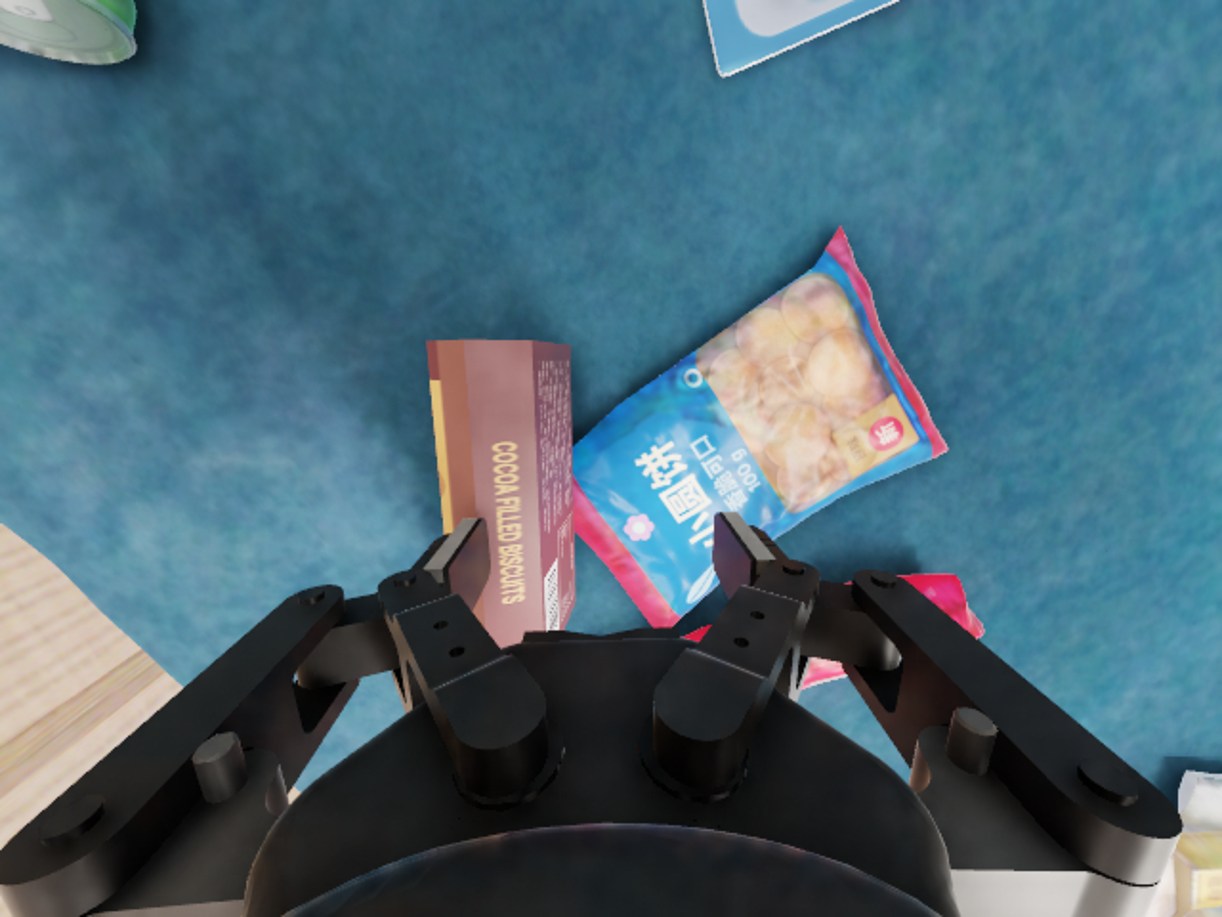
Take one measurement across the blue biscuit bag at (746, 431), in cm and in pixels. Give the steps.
Physical size ≈ 17.4 cm
Endpoints: (580, 538), (887, 342)
Size in pixels = √((887 − 580)² + (538 − 342)²) = 364 px
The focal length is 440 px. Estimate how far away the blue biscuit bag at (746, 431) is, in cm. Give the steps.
Depth = focal length × physical size / size in pixels = 440 × 17.4 / 364 = 21.0 cm
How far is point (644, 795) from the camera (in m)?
0.055
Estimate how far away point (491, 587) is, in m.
0.160
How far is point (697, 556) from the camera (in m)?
0.225
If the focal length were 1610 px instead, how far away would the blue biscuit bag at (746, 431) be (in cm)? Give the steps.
Depth = focal length × physical size / size in pixels = 1610 × 17.4 / 364 = 77.0 cm
